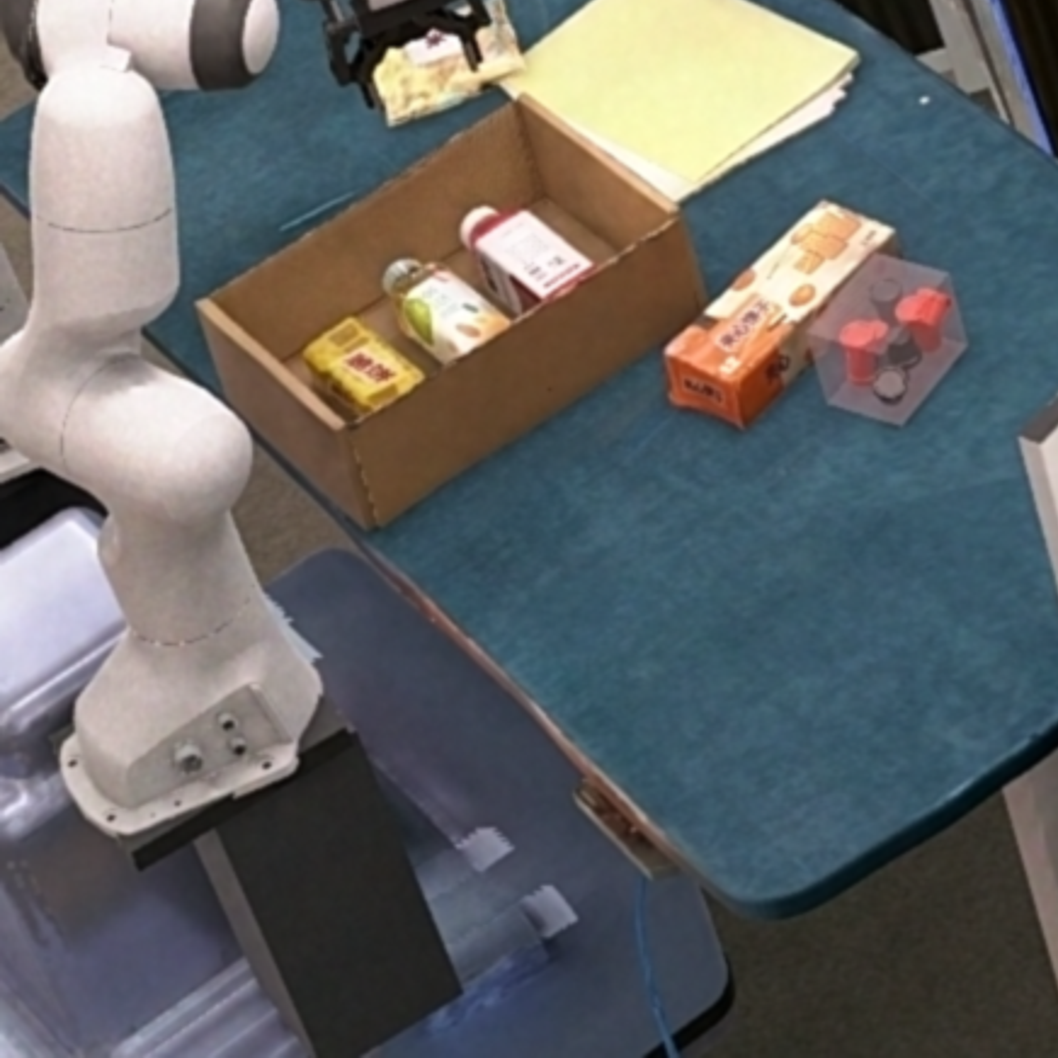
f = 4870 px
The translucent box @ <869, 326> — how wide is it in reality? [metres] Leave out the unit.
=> 0.15
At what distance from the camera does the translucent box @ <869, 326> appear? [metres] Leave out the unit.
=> 4.11
